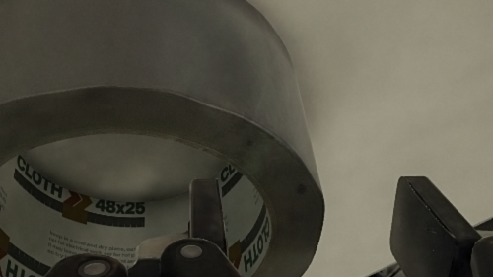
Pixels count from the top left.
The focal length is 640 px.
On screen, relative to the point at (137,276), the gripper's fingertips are higher.
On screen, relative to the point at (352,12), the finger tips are lower.
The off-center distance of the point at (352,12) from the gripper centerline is 14 millimetres right.
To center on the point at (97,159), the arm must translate left.
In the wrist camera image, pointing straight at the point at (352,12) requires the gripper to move up.
